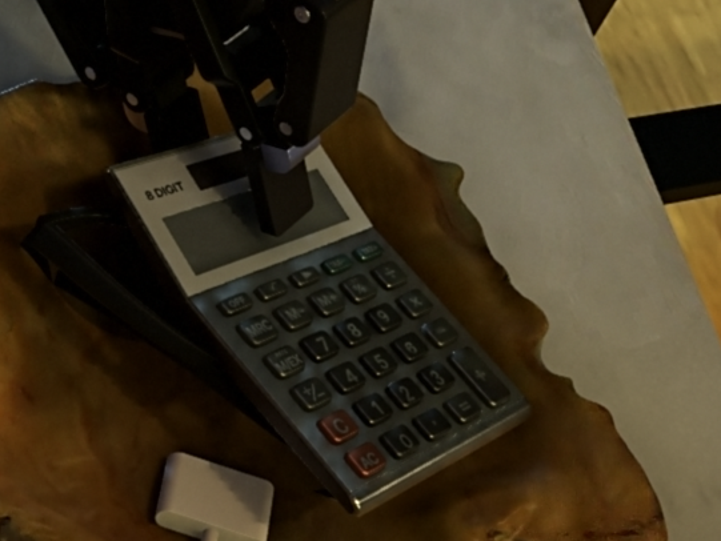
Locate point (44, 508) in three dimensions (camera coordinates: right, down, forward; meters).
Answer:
(-0.098, 0.074, 0.565)

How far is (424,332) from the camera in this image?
628 millimetres

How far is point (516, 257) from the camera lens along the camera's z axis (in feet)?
2.34

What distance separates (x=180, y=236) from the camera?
0.59m

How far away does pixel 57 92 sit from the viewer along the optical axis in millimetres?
628

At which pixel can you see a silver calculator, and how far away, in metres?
(401, 400), 0.596 metres

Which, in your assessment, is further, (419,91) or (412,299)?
(419,91)

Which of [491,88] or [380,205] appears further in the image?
[491,88]

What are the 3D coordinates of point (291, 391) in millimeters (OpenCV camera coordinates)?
(-22, 38, 575)

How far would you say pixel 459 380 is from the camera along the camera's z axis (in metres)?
0.62

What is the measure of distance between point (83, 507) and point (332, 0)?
0.596 ft

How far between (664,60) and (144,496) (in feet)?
4.42

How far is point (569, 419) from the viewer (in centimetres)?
63.2

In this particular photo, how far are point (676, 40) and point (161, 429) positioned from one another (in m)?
1.35

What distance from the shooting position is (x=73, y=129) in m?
0.63

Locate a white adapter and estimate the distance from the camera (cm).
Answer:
(204, 512), 59.4 cm

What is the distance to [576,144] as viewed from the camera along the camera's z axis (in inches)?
29.62

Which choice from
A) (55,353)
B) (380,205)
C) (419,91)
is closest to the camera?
(55,353)

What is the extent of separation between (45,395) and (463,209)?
167mm
